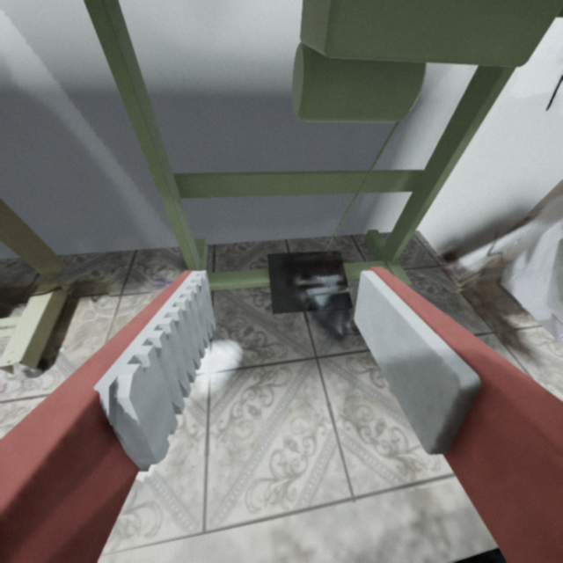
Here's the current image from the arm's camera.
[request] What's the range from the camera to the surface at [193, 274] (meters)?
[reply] about 0.064 m
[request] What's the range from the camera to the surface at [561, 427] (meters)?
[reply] about 0.025 m
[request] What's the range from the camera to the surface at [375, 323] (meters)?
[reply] about 0.059 m
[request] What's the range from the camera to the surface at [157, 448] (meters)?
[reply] about 0.038 m
